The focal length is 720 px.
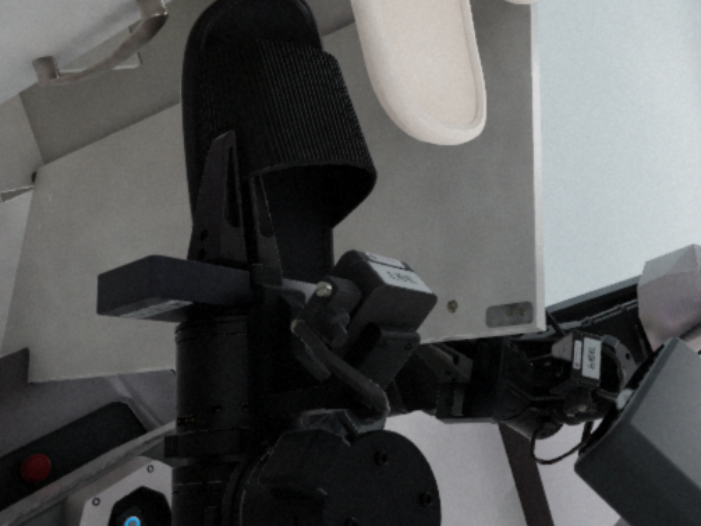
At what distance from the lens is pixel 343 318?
0.26 meters

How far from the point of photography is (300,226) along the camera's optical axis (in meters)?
0.42

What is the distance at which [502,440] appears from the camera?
6.734ft

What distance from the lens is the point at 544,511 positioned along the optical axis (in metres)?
2.04

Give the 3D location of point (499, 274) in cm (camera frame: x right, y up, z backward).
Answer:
(9.6, -0.7, -45.5)

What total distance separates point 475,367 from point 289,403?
11.31 inches

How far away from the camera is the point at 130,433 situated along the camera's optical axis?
92.5 cm

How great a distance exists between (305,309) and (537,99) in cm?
28.4

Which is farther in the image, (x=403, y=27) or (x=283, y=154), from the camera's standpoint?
(x=283, y=154)

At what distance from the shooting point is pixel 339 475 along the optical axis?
0.24 metres

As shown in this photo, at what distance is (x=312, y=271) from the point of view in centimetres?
42.5

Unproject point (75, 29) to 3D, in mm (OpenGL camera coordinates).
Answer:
(-131, 112, -356)

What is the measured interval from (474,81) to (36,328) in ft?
2.23

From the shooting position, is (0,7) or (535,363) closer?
(0,7)

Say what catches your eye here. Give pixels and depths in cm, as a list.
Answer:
- cream slipper [413,2]: 33.4 cm

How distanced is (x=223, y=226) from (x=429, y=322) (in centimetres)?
19.3

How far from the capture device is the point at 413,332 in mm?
285

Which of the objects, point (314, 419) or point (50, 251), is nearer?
point (314, 419)
